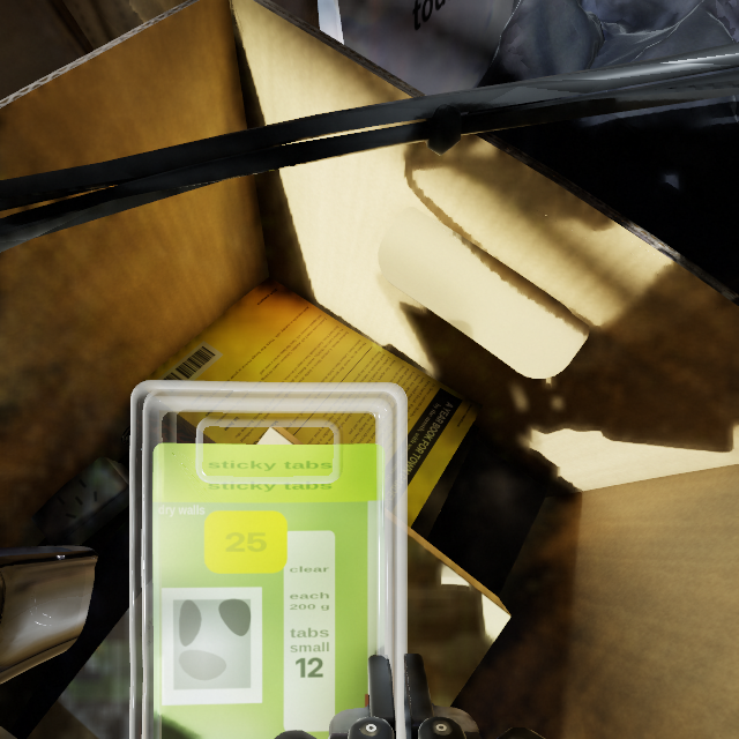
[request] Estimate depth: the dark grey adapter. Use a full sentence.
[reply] The distance between the lens and the dark grey adapter is 290 millimetres.
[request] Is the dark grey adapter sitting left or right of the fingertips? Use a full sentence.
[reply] To reach the dark grey adapter, the hand has to go left.
